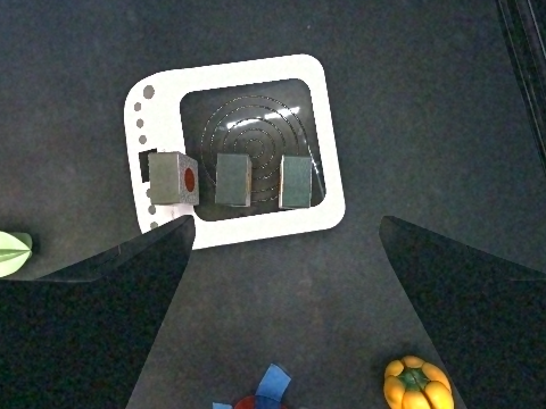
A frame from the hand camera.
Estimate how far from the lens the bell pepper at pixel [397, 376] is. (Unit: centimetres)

20.9

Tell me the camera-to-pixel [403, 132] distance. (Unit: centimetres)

23.9

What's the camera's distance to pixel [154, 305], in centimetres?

7.9

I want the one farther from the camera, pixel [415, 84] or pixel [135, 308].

pixel [415, 84]

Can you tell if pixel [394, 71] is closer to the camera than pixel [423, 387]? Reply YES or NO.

NO

